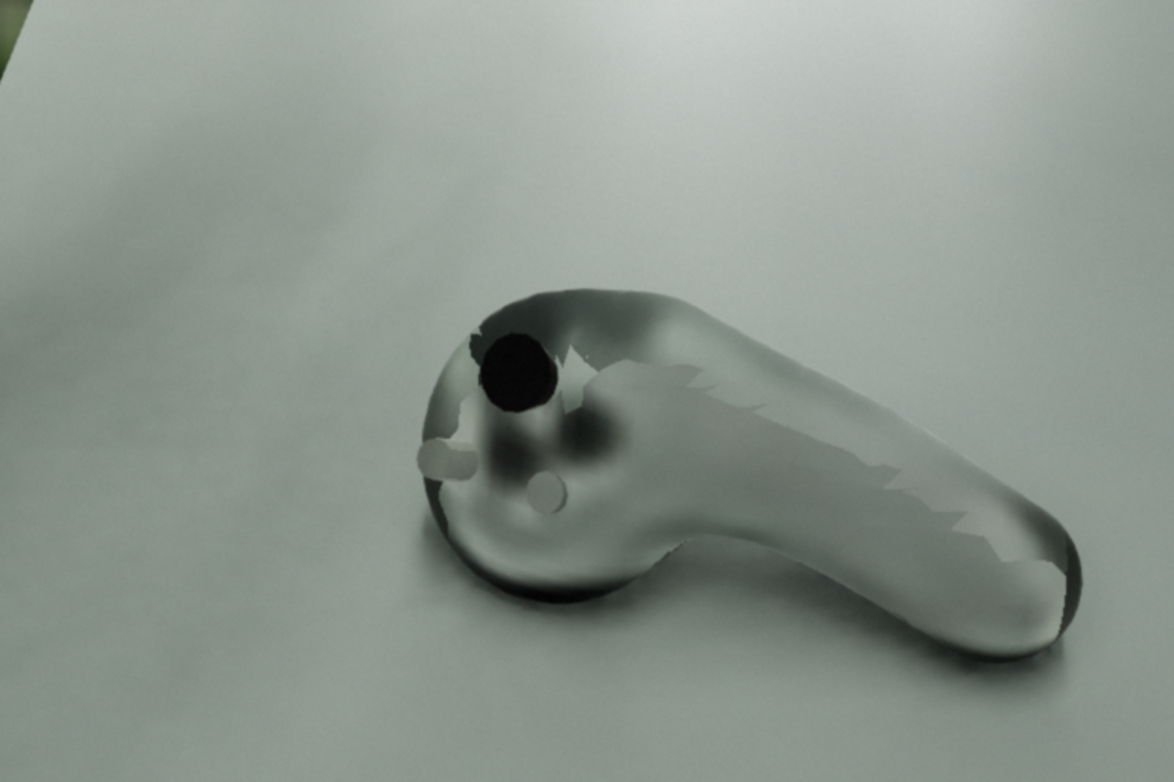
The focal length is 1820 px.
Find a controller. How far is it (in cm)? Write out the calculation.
Pixel: (568, 486)
Opposite edges: (423, 423), (1043, 507)
Size in pixels = sqrt((1043 - 423)**2 + (507 - 423)**2) = 626 px
Real size ~ 11.7 cm
Distance from the camera = focal length * real size / size in pixels = 1820 * 11.7 / 626 = 34.0 cm
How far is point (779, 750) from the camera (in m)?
0.32
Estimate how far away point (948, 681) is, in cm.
33.6
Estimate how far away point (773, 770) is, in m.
0.32
